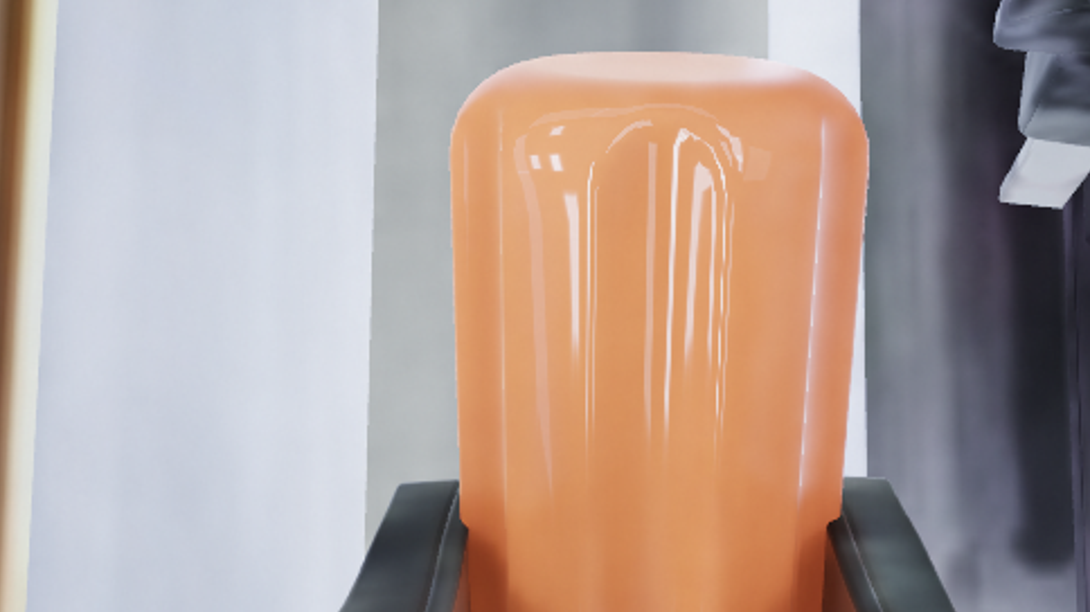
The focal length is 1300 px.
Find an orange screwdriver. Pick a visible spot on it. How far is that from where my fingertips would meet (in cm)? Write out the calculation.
Where the fingertips would meet: pixel (645, 585), depth: about 11.1 cm
Orange screwdriver: pixel (642, 327), depth: about 8.3 cm
Ahead = object depth - fingertip depth = 8.3 - 11.1 = -2.8 cm
Right of the fingertips: about 0.0 cm
Down from the fingertips: about -2.1 cm
Total distance = sqrt(ahead^2 + right^2 + down^2) = sqrt((-2.8)^2 + 0.0^2 + (-2.1)^2) = 3.5 cm
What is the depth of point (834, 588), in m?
0.09
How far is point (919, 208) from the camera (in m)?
0.93
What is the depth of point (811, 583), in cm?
9.8
